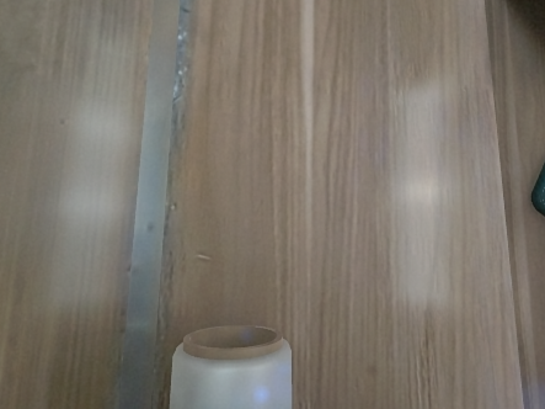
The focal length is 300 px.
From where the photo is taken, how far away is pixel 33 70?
0.586 feet

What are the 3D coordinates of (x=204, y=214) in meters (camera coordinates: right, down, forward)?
(-0.042, 0.006, 0.188)

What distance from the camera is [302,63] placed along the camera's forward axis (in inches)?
8.58

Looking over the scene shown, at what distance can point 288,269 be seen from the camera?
195 millimetres

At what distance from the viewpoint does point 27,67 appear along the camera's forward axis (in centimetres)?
17.8

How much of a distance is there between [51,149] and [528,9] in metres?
0.488

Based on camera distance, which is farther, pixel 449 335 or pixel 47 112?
pixel 449 335

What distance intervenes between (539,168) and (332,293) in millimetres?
275

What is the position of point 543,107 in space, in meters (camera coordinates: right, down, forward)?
(0.292, -0.104, 0.316)

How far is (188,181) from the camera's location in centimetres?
18.9

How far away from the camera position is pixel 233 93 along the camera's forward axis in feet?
0.667

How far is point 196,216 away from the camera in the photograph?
18.7 centimetres

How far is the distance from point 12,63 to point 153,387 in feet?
0.669

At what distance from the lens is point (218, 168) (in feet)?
0.636

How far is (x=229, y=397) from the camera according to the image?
98 millimetres

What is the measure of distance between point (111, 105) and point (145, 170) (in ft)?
0.151

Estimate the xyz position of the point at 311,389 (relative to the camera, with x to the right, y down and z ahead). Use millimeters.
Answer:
(25, 115, 187)

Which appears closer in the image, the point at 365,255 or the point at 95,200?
the point at 95,200

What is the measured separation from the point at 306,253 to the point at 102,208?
5.03 inches

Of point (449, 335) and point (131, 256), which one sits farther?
point (449, 335)

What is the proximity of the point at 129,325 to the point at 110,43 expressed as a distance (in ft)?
0.569
